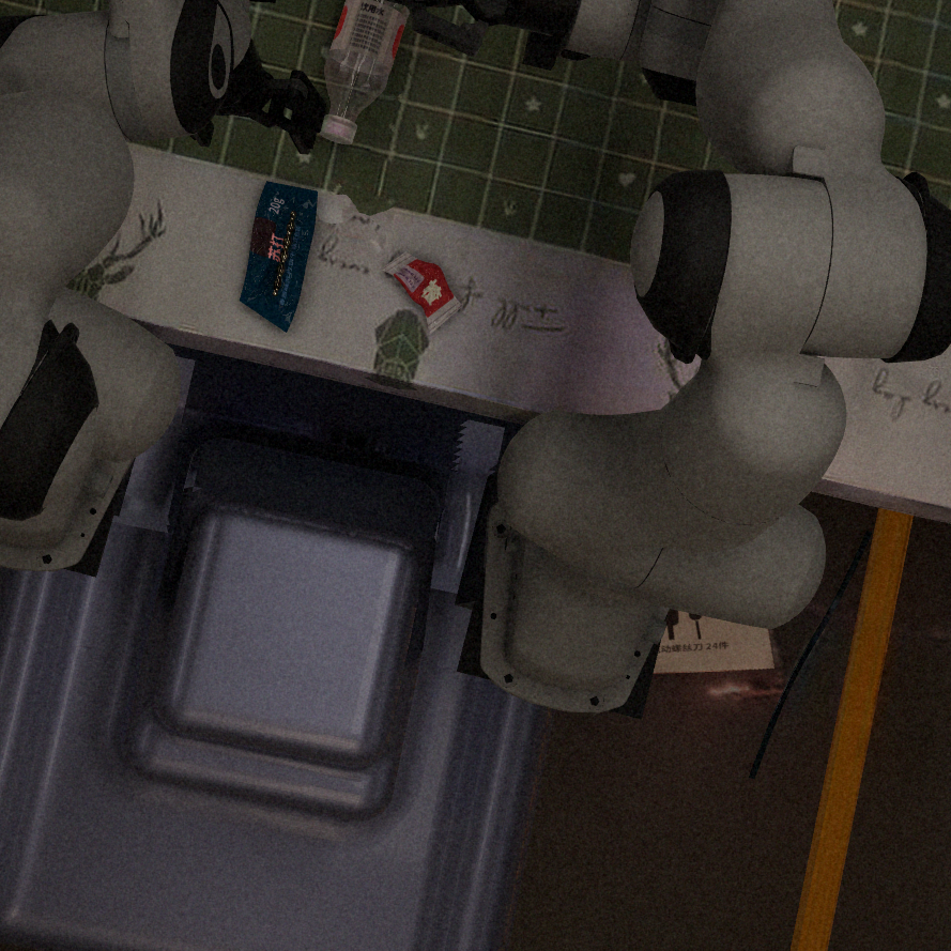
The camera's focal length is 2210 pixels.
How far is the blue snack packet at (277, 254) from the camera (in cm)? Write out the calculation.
Real span: about 12.3 cm
Opposite edges: (265, 318), (292, 186)
Apparent span = sqrt((292 - 265)^2 + (318 - 186)^2) = 135 px
Distance from the camera = focal length * real span / apparent span = 2210 * 12.3 / 135 = 201.4 cm
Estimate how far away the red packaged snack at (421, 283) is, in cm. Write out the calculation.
Real span: about 7.1 cm
Opposite edges: (401, 255), (447, 318)
Apparent span = sqrt((447 - 401)^2 + (318 - 255)^2) = 78 px
Distance from the camera = focal length * real span / apparent span = 2210 * 7.1 / 78 = 201.2 cm
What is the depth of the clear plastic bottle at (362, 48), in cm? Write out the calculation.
Real span: about 5.7 cm
Opposite edges: (333, 39), (394, 58)
Apparent span = sqrt((394 - 333)^2 + (58 - 39)^2) = 64 px
Distance from the camera = focal length * real span / apparent span = 2210 * 5.7 / 64 = 196.8 cm
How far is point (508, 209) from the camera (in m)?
2.031
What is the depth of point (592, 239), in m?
2.038
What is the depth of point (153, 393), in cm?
158.6
